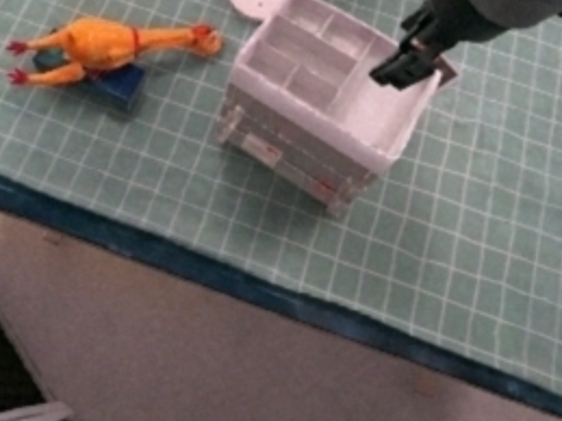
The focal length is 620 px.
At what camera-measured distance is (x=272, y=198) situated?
3.000 feet

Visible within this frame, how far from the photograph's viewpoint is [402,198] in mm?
956

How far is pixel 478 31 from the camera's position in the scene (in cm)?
52.8

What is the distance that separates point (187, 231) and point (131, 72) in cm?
24.9

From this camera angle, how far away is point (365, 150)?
712 mm

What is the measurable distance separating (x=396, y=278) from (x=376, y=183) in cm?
13.8

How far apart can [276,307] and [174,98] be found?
13.29 inches

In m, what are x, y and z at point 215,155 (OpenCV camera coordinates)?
(-0.100, -0.086, 0.916)

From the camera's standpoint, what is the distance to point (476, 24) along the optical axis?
0.52m

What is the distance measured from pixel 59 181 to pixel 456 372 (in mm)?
595

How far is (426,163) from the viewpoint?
38.52 inches

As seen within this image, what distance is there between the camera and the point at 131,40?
864 millimetres

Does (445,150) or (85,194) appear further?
(445,150)

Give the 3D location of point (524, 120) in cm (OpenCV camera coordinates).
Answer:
(37.5, -15.1, 103.1)

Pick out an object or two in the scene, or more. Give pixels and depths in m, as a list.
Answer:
- dark blue box [111, 83]: 0.875 m
- orange rubber chicken [87, 37]: 0.819 m
- white drawers [337, 135]: 0.717 m

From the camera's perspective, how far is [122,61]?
86.8 centimetres
